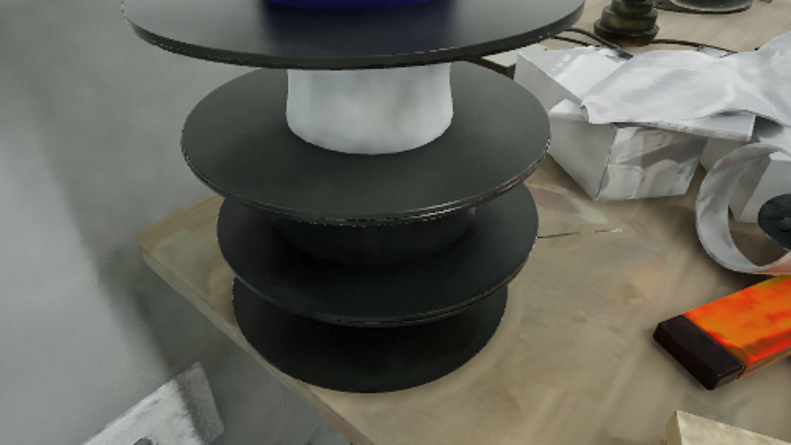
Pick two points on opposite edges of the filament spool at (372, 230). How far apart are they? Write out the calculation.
Real span ≈ 19.2 cm
Edges: (216, 229), (537, 232)
Apparent span = √((537 - 216)² + (232 - 229)²) = 321 px
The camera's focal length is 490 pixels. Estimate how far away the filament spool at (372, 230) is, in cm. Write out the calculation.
Distance from the camera = focal length · real span / apparent span = 490 · 19.2 / 321 = 29.3 cm
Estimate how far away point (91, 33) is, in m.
0.340
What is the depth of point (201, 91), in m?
0.420
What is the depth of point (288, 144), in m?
0.247
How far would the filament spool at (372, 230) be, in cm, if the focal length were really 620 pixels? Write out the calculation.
Distance from the camera = focal length · real span / apparent span = 620 · 19.2 / 321 = 37.1 cm
